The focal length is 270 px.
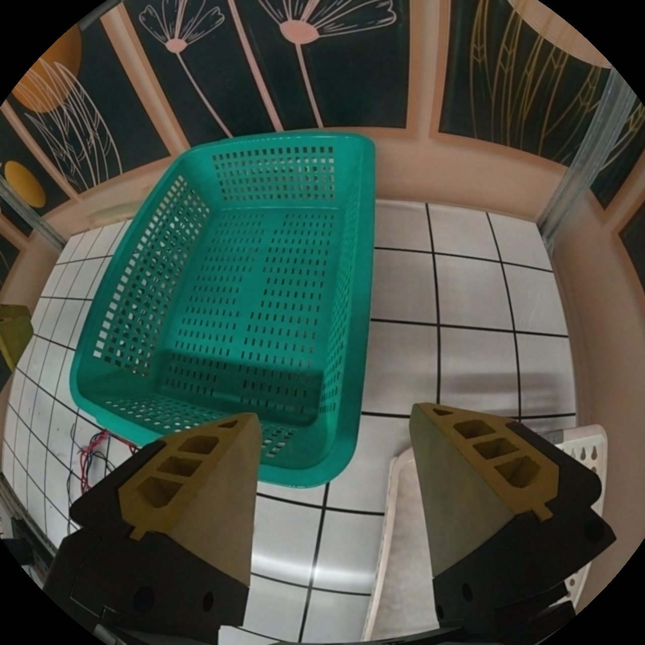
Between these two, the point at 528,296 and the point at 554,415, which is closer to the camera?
the point at 554,415

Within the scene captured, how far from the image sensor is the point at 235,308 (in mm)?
297

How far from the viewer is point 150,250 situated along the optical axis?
258 mm

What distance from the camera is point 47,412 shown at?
0.942ft

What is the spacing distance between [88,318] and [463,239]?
0.453 m

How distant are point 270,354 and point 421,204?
299 mm

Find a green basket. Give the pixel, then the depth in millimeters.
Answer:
(314,465), 139 millimeters

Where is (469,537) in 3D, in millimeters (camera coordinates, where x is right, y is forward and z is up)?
(34, 41, -50)

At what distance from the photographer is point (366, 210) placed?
20.5 centimetres

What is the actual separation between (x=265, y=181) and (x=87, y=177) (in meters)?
0.410

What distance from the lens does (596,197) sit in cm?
20.3

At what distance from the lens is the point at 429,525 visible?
2.58 inches

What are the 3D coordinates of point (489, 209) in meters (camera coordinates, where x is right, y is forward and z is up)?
(0.274, 0.352, 0.185)

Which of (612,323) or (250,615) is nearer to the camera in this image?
(250,615)

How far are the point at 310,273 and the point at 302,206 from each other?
0.114 meters

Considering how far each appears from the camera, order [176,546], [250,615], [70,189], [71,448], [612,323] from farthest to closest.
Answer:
1. [70,189]
2. [71,448]
3. [612,323]
4. [250,615]
5. [176,546]

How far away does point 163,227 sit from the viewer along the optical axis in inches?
11.15

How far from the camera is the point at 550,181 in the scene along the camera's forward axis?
0.854ft
